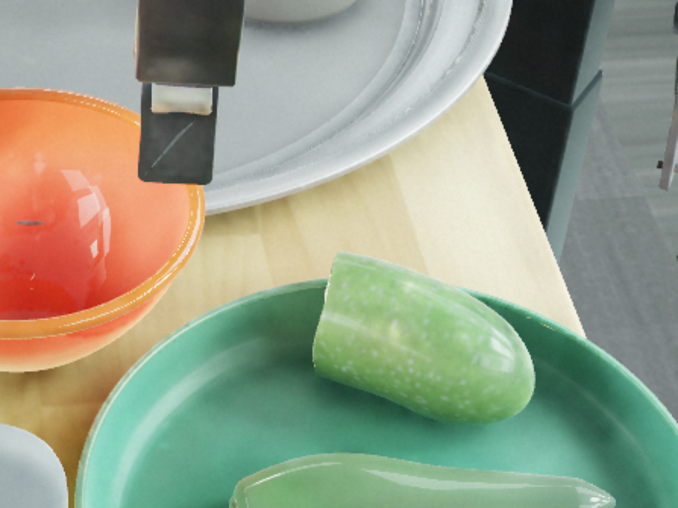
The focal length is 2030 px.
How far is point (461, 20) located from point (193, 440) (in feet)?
0.77

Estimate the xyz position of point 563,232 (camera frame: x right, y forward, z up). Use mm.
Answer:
(145, 1309, 14)

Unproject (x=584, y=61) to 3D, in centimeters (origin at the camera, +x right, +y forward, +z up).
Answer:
(14.4, 118.5, 11.3)

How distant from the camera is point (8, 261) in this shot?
66.5cm

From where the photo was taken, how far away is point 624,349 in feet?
5.74

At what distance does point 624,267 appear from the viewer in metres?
1.82

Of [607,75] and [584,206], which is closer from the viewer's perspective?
[584,206]

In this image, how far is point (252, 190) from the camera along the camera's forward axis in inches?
27.11

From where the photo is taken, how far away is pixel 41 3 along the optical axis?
2.535 ft

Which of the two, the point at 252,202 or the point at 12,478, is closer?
the point at 12,478

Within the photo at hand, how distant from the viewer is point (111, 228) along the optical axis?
662 mm

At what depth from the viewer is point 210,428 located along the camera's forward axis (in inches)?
24.48

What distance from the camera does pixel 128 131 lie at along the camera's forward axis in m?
0.65

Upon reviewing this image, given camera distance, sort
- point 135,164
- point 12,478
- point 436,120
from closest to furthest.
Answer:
point 12,478 < point 135,164 < point 436,120

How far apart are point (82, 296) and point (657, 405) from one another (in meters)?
0.19

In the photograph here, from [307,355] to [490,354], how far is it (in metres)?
0.07

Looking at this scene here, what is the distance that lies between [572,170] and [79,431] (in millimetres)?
685

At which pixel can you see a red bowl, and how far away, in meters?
[72,164], 0.665 meters
